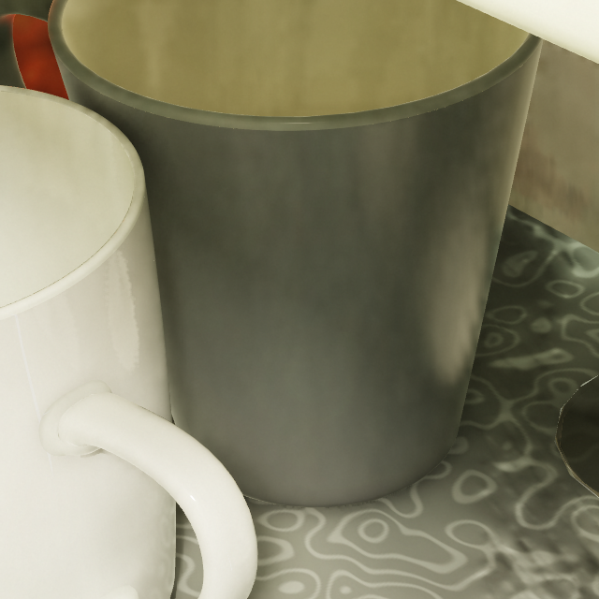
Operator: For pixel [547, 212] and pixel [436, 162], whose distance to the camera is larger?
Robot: Pixel [547, 212]
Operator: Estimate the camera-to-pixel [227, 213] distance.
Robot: 40.8 centimeters
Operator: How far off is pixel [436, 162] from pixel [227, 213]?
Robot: 4.0 centimeters
